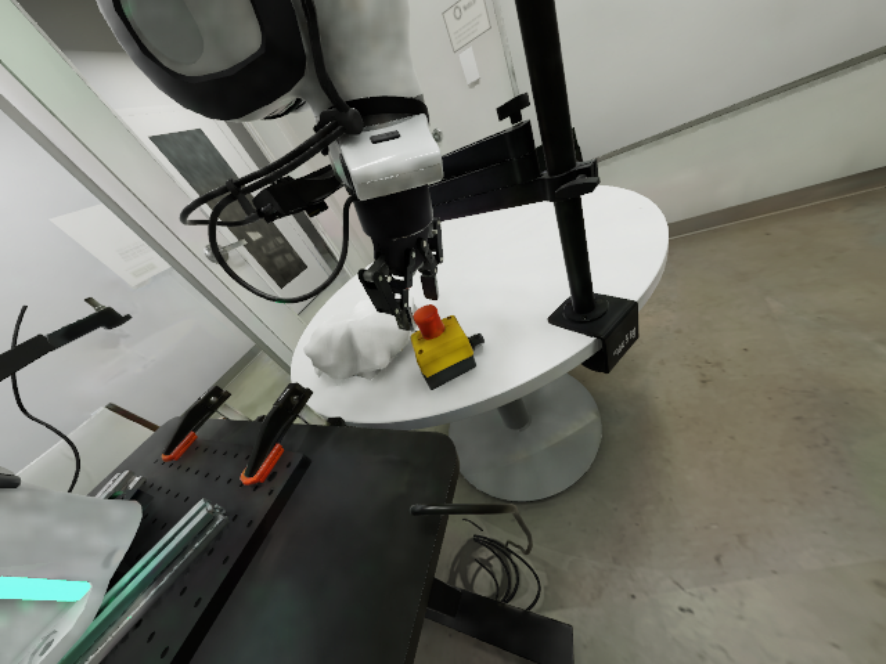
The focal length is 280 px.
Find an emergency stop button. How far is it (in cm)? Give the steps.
Location: (438, 338)
Edges: (426, 304), (461, 374)
Size in the image = √((461 - 426)² + (374 - 304)²) = 78 px
Real size ≈ 11.1 cm
Distance = focal length × real size / size in the image = 280 × 11.1 / 78 = 39.8 cm
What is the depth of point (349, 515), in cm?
22.2
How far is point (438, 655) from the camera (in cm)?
70.2
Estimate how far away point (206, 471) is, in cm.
32.3
